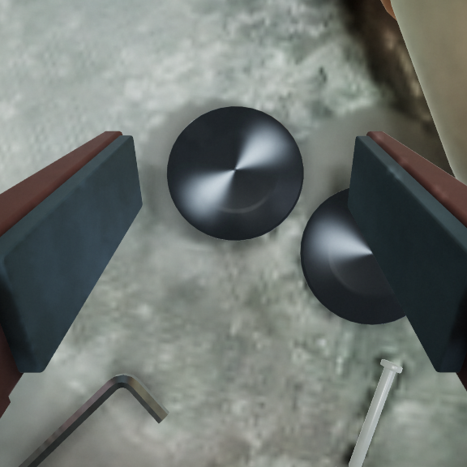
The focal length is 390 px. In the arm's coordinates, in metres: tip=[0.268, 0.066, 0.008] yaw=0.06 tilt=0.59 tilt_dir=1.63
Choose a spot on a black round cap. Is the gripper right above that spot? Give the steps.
Black round cap: pixel (224, 147)
Spot straight below the gripper: (245, 186)
Error right in the image ~ -0.007 m
Error up in the image ~ 0.013 m
Image right, in the arm's axes = (cos(yaw), sin(yaw)) = (cos(0.06), sin(0.06)) = (0.998, 0.060)
Image up, in the arm's axes = (-sin(yaw), cos(yaw)) = (-0.060, 0.998)
Move = error right * image right + error up * image up = -0.007 * (0.998, 0.060) + 0.013 * (-0.060, 0.998) = (-0.008, 0.013) m
New position = tip + move = (0.268, 0.066) + (-0.008, 0.013) = (0.260, 0.079) m
Distance to move = sqrt((-0.008)**2 + 0.013**2) = 0.015 m
Lined up (within 0.02 m)? 0.015 < 0.02, so yes
